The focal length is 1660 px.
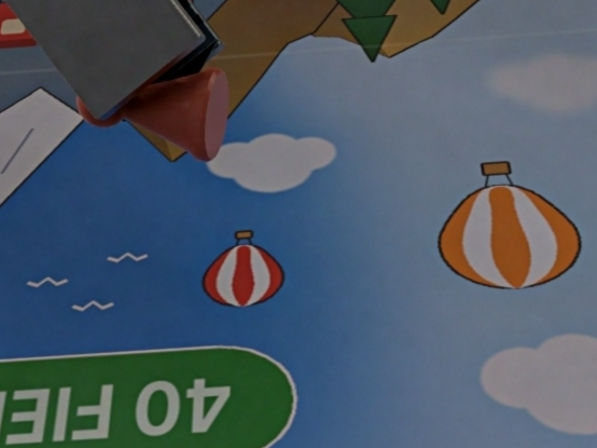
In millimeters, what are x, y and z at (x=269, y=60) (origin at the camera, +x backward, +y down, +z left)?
(-394, -39, 7)

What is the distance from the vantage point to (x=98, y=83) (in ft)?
0.946

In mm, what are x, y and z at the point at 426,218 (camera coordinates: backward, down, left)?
(-346, -1, -26)

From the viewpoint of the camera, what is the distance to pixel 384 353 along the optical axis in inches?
12.46

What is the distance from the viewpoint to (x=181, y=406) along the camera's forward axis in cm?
31.0

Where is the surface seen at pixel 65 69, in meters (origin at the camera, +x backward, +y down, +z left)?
(-0.289, -0.027, 0.041)

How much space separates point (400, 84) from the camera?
383 mm

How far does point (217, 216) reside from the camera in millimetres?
351

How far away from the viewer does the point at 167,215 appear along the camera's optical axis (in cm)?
35.3

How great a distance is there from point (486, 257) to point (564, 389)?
39 millimetres

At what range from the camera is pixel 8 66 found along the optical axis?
400 millimetres

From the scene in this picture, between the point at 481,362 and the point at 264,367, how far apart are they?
0.041 m

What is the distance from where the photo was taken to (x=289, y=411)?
1.006ft

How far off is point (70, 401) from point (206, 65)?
4.32 inches

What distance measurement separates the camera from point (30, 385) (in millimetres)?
317
